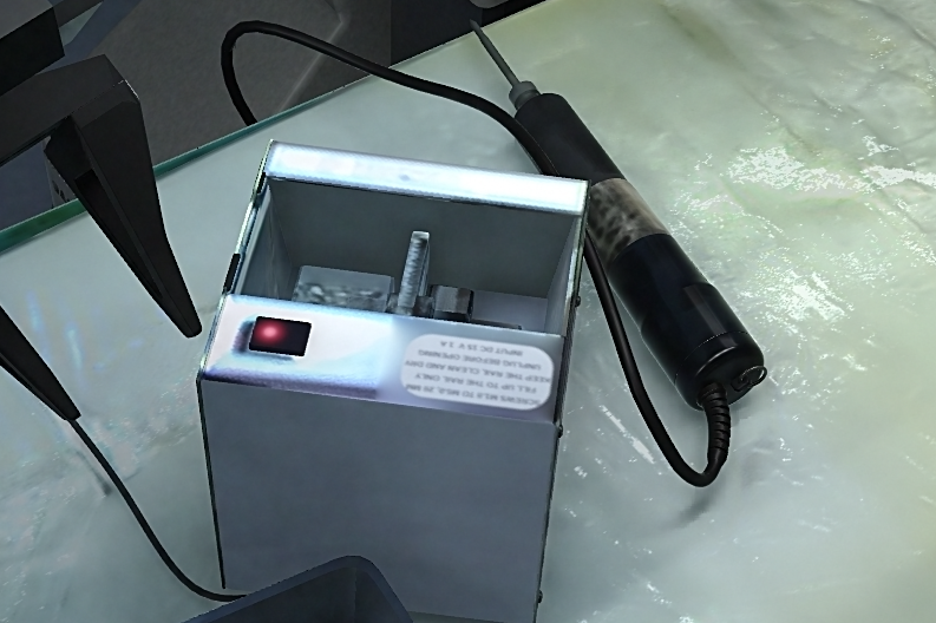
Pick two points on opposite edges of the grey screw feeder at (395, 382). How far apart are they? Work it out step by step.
Physical size ~ 12.6 cm
Opposite edges: (202, 358), (564, 403)
Size in the image = sqrt((564 - 202)**2 + (403 - 358)**2) = 365 px
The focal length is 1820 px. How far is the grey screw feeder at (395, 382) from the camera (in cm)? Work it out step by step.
Distance = focal length * physical size / size in the image = 1820 * 12.6 / 365 = 62.8 cm
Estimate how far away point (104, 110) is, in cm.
51.9
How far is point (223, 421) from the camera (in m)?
0.638
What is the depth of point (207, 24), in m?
1.420
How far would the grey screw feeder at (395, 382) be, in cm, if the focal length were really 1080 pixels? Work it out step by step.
Distance = focal length * physical size / size in the image = 1080 * 12.6 / 365 = 37.3 cm
